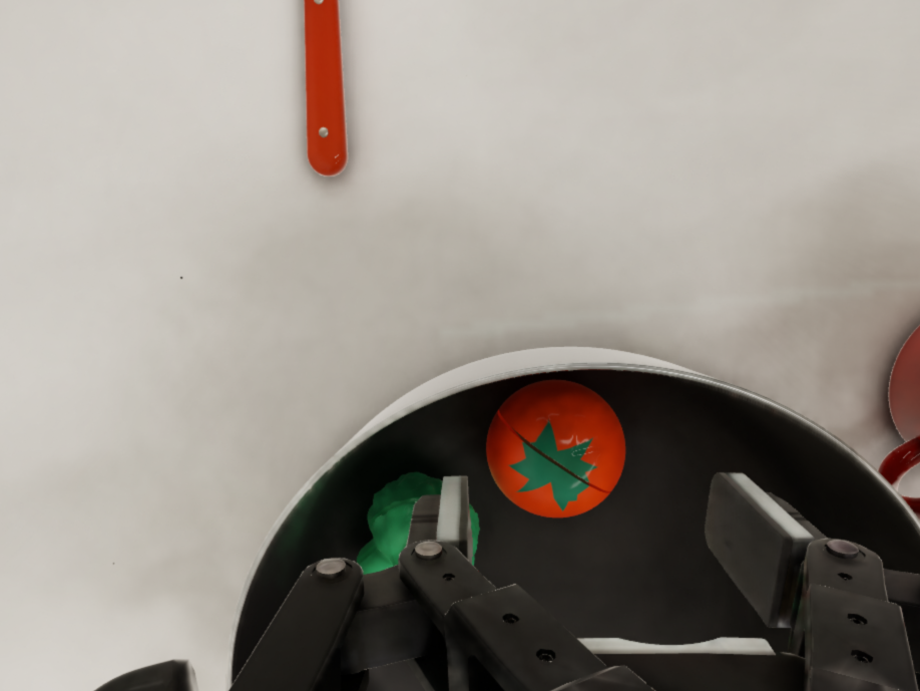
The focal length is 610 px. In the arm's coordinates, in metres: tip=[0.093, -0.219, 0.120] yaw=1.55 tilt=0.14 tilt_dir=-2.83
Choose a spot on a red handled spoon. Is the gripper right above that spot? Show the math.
Red handled spoon: pixel (325, 67)
Where the gripper would land: (555, 437)
Gap right in the image: about -0.094 m
Gap up in the image: about 0.148 m
Image right, in the arm's axes = (cos(yaw), sin(yaw)) = (cos(1.55), sin(1.55)) = (0.021, 1.000)
Image up, in the arm's axes = (-sin(yaw), cos(yaw)) = (-1.000, 0.021)
Move = gap right * image right + gap up * image up = -0.094 * (0.021, 1.000) + 0.148 * (-1.000, 0.021) = (-0.150, -0.091) m
Goal = tip + move = (0.093, -0.219) + (-0.150, -0.091) = (-0.057, -0.310) m
Length of the move = sqrt((-0.150)^2 + (-0.091)^2) = 0.175 m
Lined up (within 0.02 m)? 0.175 >= 0.02, so no
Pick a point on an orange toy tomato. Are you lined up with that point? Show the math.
Orange toy tomato: pixel (555, 463)
Where the gripper would land: (555, 437)
Gap right in the image: about 0.001 m
Gap up in the image: about -0.011 m
Image right, in the arm's axes = (cos(yaw), sin(yaw)) = (cos(1.55), sin(1.55)) = (0.021, 1.000)
Image up, in the arm's axes = (-sin(yaw), cos(yaw)) = (-1.000, 0.021)
Move = gap right * image right + gap up * image up = 0.001 * (0.021, 1.000) + (-0.011) * (-1.000, 0.021) = (0.011, 0.001) m
Goal = tip + move = (0.093, -0.219) + (0.011, 0.001) = (0.104, -0.218) m
Length of the move = sqrt(0.011^2 + 0.001^2) = 0.011 m
Lined up (within 0.02 m)? 0.011 < 0.02, so yes
